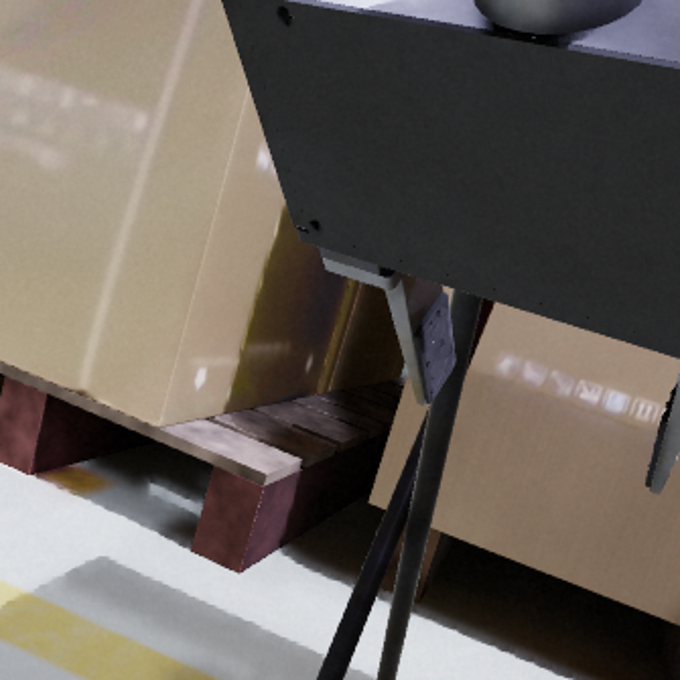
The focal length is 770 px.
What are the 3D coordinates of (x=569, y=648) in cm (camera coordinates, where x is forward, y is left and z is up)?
(133.1, -41.3, -55.6)

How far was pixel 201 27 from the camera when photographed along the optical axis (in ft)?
4.149

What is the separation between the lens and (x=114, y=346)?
4.470ft

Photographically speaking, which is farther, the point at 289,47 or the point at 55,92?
the point at 55,92

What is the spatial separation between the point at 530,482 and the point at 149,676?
2.053 feet

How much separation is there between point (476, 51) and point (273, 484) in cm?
118.2

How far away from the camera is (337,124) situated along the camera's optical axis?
0.668 ft

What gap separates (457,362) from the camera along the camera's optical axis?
1.803ft

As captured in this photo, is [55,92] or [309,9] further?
[55,92]

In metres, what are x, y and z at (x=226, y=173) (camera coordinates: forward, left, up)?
(1.262, 0.176, 0.262)

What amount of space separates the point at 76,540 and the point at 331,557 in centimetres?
45.3

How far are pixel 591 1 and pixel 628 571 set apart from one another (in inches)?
46.36

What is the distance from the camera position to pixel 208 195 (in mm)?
1276

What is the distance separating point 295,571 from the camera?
135.5cm

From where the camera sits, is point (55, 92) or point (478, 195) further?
point (55, 92)

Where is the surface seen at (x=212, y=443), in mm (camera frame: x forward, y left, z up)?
(1338, 214, -179)

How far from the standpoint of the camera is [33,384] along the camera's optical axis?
1441 millimetres

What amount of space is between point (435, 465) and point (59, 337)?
38.42 inches

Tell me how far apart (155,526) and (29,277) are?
493 millimetres

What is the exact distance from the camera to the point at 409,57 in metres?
0.175

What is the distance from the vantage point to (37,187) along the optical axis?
140.8 cm
